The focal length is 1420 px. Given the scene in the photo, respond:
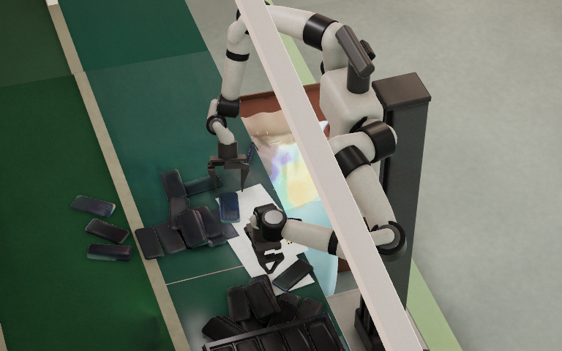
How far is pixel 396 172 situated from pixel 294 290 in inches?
16.71

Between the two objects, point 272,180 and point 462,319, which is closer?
point 272,180

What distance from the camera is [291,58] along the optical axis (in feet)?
18.73

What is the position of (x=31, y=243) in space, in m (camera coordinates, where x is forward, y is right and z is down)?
(3.924, -0.688, 0.189)

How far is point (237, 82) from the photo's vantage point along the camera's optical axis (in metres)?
3.93

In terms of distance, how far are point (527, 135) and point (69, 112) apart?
6.279 feet

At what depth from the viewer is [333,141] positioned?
351.9 cm

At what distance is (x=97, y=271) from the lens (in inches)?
151.69

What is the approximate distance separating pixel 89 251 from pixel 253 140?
772mm

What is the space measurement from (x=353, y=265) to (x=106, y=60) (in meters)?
2.15

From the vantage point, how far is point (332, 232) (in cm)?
344.2

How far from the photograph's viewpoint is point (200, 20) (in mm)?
5882

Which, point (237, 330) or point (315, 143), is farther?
point (237, 330)

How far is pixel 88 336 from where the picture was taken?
12.114 feet

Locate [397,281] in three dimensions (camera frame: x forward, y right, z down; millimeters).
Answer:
(4182, 343, 313)

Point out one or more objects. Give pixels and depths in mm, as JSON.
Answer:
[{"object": "black tray", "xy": [263, 332], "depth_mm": 3589}, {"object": "large white sheet", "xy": [241, 248], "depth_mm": 3913}, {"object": "dark blue slab", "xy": [231, 207], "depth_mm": 4016}]

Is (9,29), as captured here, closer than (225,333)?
No

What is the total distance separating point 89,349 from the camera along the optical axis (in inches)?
144.14
